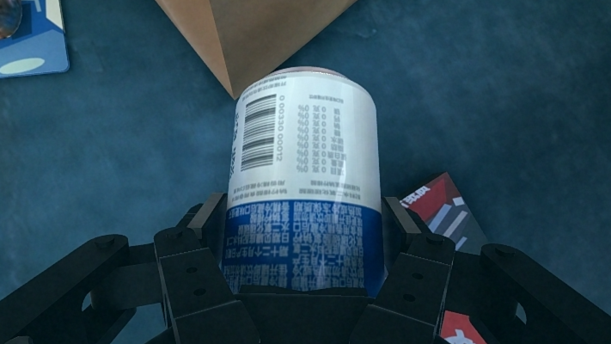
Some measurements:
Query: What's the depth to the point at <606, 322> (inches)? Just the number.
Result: 2.9
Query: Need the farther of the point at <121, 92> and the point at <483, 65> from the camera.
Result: point at <483, 65>
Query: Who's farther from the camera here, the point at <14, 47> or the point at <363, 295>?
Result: point at <14, 47>
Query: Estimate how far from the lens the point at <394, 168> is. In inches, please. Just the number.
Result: 9.2
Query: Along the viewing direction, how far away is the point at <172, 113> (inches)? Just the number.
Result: 8.5
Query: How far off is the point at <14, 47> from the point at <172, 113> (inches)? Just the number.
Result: 3.9
